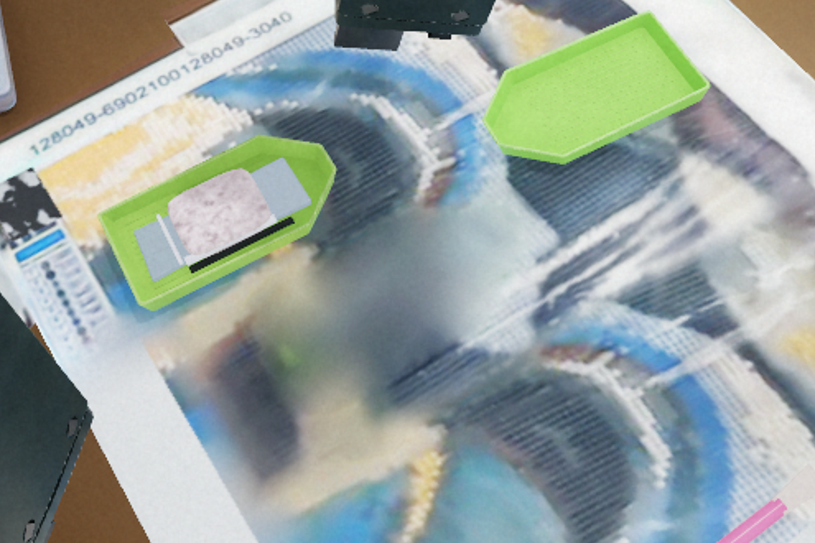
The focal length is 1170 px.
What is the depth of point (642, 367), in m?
0.425
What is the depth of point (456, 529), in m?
0.397
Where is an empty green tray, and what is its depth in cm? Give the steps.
Location: (540, 91)
Endpoints: (492, 136), (682, 49)
Size in pixels = sqrt((682 - 492)^2 + (136 - 49)^2) = 209 px
Actual size ≈ 8.9 cm
Depth = focal length * actual size / size in pixels = 1170 * 8.9 / 209 = 49.8 cm
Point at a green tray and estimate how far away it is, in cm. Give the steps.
Location: (125, 249)
Endpoints: (120, 264), (330, 159)
Size in pixels = sqrt((330 - 120)^2 + (264 - 159)^2) = 235 px
Actual size ≈ 9.1 cm
Depth = focal length * actual size / size in pixels = 1170 * 9.1 / 235 = 45.3 cm
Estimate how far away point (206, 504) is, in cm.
40.5
